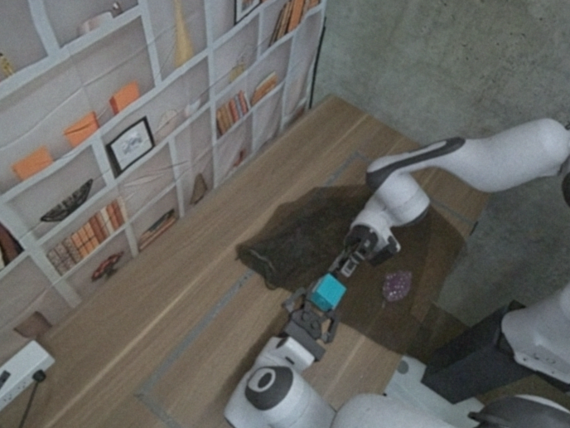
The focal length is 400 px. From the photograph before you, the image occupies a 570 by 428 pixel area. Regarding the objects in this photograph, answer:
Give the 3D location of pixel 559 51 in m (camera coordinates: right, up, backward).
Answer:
(0.753, 0.446, -1.098)

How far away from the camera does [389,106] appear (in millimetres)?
1541

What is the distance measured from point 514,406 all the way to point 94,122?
728mm

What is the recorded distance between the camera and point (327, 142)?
4.891ft

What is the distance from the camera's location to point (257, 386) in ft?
2.283

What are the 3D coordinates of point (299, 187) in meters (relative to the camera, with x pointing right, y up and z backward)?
(0.049, 0.087, -1.348)

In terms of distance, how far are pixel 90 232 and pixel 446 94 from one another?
1179 millimetres

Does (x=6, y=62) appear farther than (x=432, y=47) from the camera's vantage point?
No

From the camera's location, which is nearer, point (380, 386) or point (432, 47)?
point (380, 386)

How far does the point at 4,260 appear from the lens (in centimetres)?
69.2

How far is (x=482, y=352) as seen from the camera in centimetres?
118.8

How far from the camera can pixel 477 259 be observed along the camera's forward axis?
1.758m

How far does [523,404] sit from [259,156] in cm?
111.2

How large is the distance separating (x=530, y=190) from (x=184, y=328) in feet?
4.063

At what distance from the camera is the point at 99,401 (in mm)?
912

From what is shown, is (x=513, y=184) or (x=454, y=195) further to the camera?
(x=454, y=195)

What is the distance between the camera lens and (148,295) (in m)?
1.066

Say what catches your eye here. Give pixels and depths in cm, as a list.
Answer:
- teal cube (326, 289): 89.5 cm
- white power outlet box (38, 361): 89.5 cm
